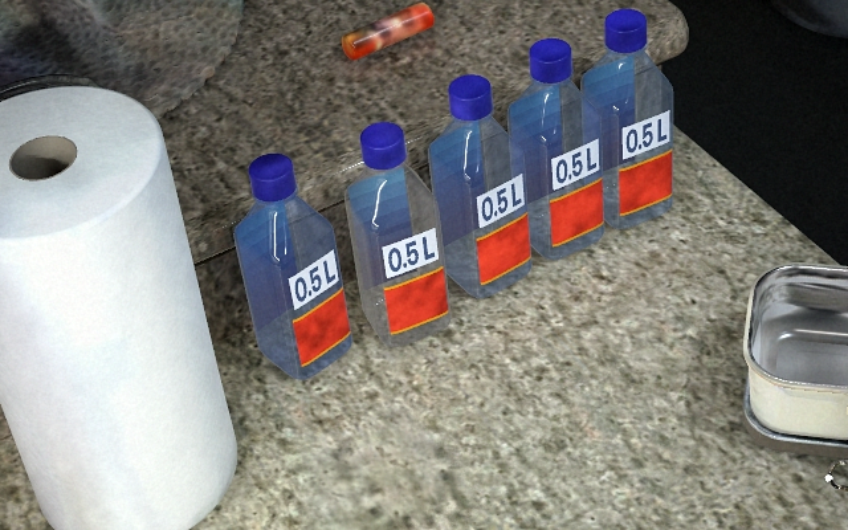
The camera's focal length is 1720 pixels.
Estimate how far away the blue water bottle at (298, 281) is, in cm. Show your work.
Physical size ≈ 7.1 cm
Endpoints: (246, 293), (340, 272)
Apparent size = √((340 - 246)² + (293 - 272)²) = 96 px
Depth = focal length × physical size / apparent size = 1720 × 7.1 / 96 = 127.2 cm
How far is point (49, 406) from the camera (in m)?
1.067
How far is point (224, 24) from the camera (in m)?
1.402
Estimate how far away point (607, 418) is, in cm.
121.2
